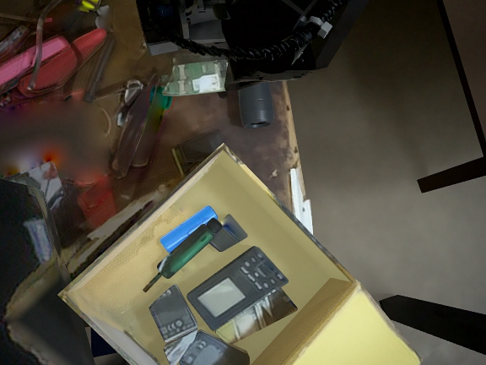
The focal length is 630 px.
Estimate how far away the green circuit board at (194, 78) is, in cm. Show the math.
Actual size ~ 3.5 cm
Opposite edges: (193, 63), (196, 93)
Apparent size = sqrt((196 - 193)**2 + (93 - 63)**2) = 30 px
Distance = focal length * actual size / apparent size = 630 * 3.5 / 30 = 73.5 cm
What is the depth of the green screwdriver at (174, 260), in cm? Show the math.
Actual size ~ 11.2 cm
Opposite edges: (142, 290), (219, 221)
Apparent size = sqrt((219 - 142)**2 + (290 - 221)**2) = 103 px
Distance = focal length * actual size / apparent size = 630 * 11.2 / 103 = 68.5 cm
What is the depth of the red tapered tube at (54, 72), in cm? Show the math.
Actual size ~ 11.1 cm
Opposite edges: (24, 95), (107, 33)
Apparent size = sqrt((107 - 24)**2 + (95 - 33)**2) = 104 px
Distance = focal length * actual size / apparent size = 630 * 11.1 / 104 = 67.2 cm
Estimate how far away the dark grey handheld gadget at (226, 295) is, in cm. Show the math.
Actual size ~ 9.3 cm
Opposite edges: (199, 315), (273, 263)
Apparent size = sqrt((273 - 199)**2 + (315 - 263)**2) = 90 px
Distance = focal length * actual size / apparent size = 630 * 9.3 / 90 = 65.1 cm
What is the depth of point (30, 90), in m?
0.68
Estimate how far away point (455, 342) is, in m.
1.04
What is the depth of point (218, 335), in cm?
66.9
